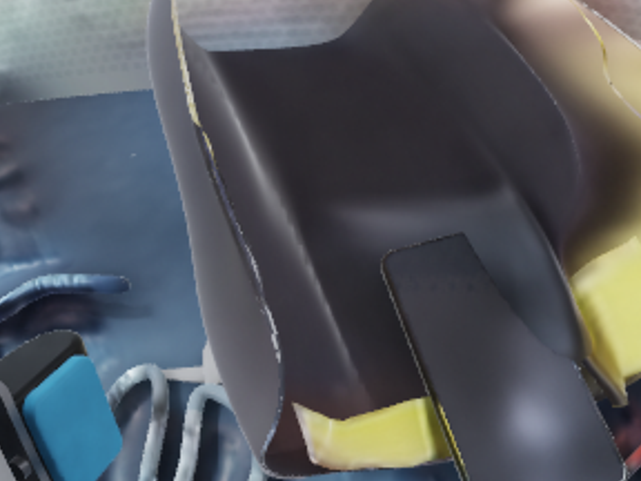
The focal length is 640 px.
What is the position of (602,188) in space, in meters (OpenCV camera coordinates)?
(0.134, -0.027, 0.286)

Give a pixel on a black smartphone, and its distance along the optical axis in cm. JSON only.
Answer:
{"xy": [508, 455], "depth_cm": 24.2}

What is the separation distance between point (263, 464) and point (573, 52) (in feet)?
0.820

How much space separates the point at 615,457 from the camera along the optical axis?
9.22 inches

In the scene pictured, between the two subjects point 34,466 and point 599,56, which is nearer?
point 34,466

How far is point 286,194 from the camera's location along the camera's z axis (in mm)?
379

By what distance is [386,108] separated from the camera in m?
0.374

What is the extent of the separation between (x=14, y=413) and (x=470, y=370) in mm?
210

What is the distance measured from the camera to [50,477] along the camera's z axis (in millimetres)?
99

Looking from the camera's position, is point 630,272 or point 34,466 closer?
point 34,466

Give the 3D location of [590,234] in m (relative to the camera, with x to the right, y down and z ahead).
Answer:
(0.130, -0.004, 0.289)

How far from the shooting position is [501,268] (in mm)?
293

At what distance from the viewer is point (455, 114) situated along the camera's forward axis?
0.358 metres

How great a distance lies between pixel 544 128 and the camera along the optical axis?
311mm

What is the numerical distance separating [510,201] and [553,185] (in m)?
0.023

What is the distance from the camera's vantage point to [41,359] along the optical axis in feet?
0.351

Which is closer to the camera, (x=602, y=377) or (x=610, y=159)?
(x=602, y=377)

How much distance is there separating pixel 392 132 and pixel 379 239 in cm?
6.5
